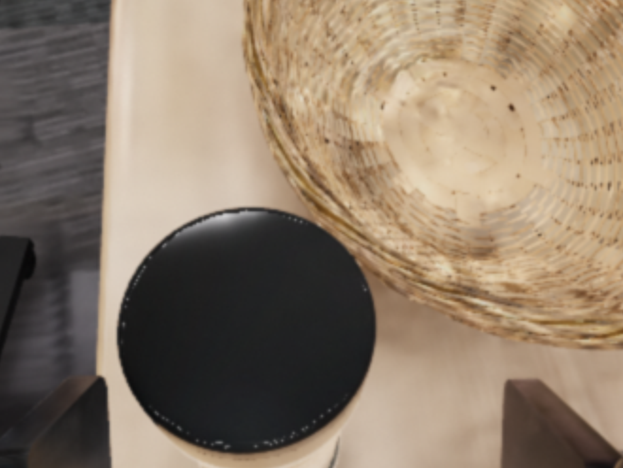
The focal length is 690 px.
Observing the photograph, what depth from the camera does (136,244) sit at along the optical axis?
0.276 meters

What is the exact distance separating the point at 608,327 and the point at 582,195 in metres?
0.105

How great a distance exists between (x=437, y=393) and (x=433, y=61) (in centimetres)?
15.1

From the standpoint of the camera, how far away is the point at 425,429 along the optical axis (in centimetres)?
24.6

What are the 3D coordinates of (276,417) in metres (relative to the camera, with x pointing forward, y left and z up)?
(0.123, 0.006, -0.033)

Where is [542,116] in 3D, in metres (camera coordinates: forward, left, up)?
(0.302, -0.101, 0.052)

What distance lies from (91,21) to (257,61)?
153.6 cm

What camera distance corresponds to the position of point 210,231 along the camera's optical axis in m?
0.140

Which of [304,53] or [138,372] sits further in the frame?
[304,53]

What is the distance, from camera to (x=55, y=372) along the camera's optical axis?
1.264m

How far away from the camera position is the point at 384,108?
305mm

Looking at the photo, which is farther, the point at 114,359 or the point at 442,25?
the point at 442,25

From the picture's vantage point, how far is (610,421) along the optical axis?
0.815 feet

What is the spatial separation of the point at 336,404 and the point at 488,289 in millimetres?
127

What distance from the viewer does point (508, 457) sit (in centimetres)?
12.5

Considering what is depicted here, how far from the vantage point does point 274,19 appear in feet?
0.914

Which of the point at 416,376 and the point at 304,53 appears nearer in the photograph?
the point at 416,376
